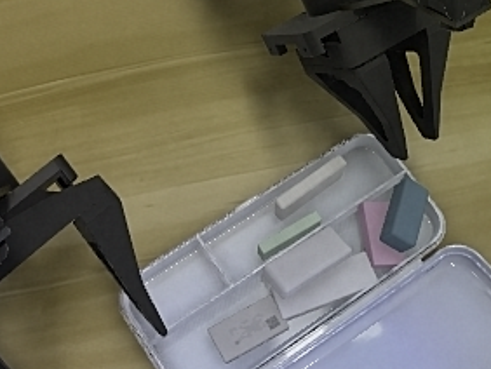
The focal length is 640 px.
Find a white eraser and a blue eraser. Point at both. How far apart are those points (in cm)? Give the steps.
White eraser: at (258, 321), depth ~ 37.7 cm
Blue eraser: at (401, 204), depth ~ 38.6 cm
Offset in the image plane ~ 11.1 cm
Depth offset = 38.6 - 37.7 = 0.9 cm
Total distance = sqrt(offset in the image plane**2 + depth offset**2) = sqrt(11.1**2 + 0.9**2) = 11.1 cm
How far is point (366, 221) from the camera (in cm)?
39.4
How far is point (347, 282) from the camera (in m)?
0.39
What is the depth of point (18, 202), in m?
0.26
